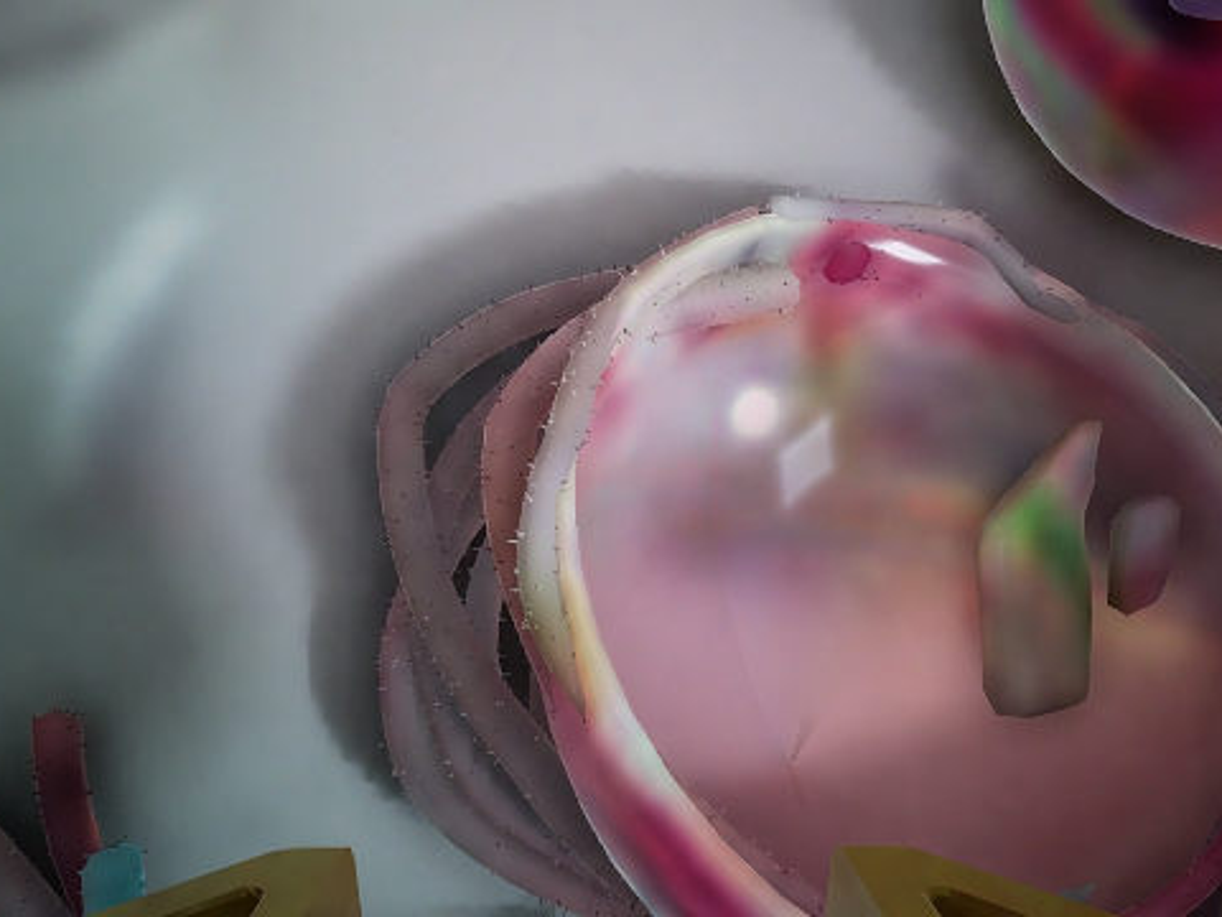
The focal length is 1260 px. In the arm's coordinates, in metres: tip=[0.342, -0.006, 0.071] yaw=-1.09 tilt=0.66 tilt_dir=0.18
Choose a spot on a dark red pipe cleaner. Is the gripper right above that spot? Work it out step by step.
Dark red pipe cleaner: at (64, 783)
Where the gripper would land: (470, 798)
Gap right in the image ≈ -0.049 m
Gap up in the image ≈ 0.002 m
Image right, in the arm's axes = (cos(yaw), sin(yaw)) = (cos(-1.09), sin(-1.09)) = (0.462, -0.887)
Image up, in the arm's axes = (-sin(yaw), cos(yaw)) = (0.887, 0.462)
Move = gap right × image right + gap up × image up = -0.049 × (0.462, -0.887) + 0.002 × (0.887, 0.462) = (-0.021, 0.044) m
Target = tip + move = (0.342, -0.006) + (-0.021, 0.044) = (0.321, 0.038) m
Length of the move = √((-0.021)² + 0.044²) = 0.049 m
Lined up (within 0.02 m)? 0.049 ≥ 0.02, so no
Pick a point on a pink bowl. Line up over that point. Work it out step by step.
Pink bowl: at (780, 380)
Where the gripper would land: (470, 798)
Gap right in the image ≈ 0.045 m
Gap up in the image ≈ 0.054 m
Image right, in the arm's axes = (cos(yaw), sin(yaw)) = (cos(-1.09), sin(-1.09)) = (0.462, -0.887)
Image up, in the arm's axes = (-sin(yaw), cos(yaw)) = (0.887, 0.462)
Move = gap right × image right + gap up × image up = 0.045 × (0.462, -0.887) + 0.054 × (0.887, 0.462) = (0.069, -0.015) m
Target = tip + move = (0.342, -0.006) + (0.069, -0.015) = (0.411, -0.021) m
Length of the move = √(0.069² + (-0.015)²) = 0.071 m
Already lined up (within 0.02 m)? 0.071 ≥ 0.02, so no
